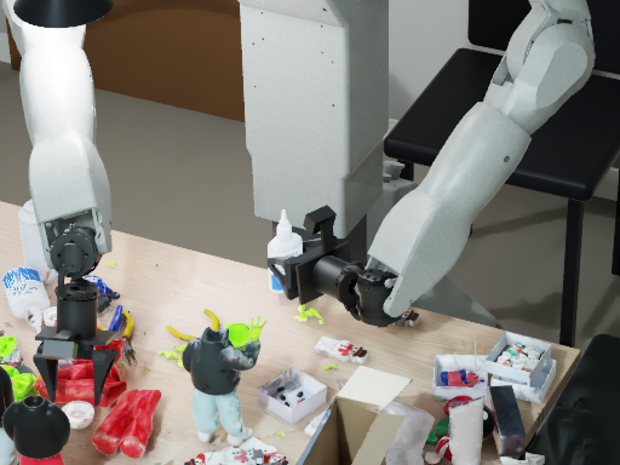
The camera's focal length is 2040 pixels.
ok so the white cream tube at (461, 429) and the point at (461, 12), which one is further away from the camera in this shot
the point at (461, 12)

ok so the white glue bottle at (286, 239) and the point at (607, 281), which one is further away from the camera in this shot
the point at (607, 281)

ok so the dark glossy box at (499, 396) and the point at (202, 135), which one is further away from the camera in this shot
the point at (202, 135)

